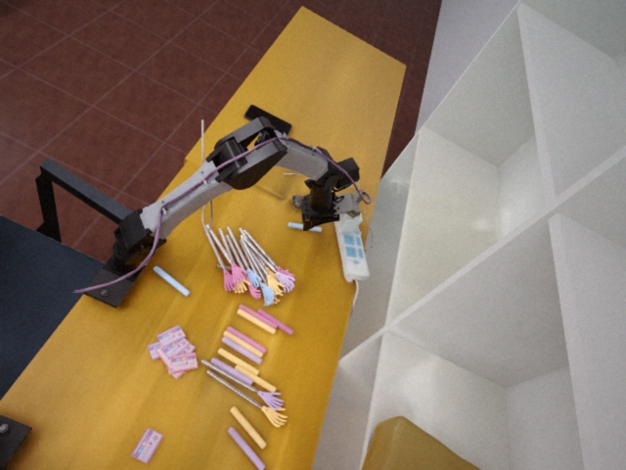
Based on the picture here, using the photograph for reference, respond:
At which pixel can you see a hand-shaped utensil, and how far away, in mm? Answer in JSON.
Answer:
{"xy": [271, 416], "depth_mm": 896}

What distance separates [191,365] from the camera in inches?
35.18

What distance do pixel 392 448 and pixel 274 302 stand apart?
49.2 cm

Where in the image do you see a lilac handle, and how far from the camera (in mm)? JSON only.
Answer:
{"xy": [230, 431], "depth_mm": 847}

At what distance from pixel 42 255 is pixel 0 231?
0.437 ft

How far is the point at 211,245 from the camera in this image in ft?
3.506

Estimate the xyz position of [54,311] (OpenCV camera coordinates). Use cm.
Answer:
(-69.9, 20.8, 112.8)

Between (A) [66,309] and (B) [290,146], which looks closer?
(B) [290,146]

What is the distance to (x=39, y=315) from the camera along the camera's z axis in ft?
3.641

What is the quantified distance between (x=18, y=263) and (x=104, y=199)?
0.301 m

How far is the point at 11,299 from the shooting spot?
110.6 centimetres

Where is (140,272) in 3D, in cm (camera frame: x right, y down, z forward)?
(-39.0, 8.5, 94.2)

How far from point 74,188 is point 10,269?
28.5 centimetres

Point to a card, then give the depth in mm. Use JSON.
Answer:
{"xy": [152, 444], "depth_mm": 792}

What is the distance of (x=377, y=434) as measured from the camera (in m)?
0.703

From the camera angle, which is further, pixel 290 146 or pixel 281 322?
pixel 281 322

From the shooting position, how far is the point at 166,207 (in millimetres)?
832

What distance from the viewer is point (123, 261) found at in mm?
886

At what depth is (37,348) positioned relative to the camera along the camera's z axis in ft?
3.502

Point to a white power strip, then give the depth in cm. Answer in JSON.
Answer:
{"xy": [351, 265], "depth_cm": 118.2}

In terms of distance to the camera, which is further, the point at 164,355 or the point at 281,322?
the point at 281,322
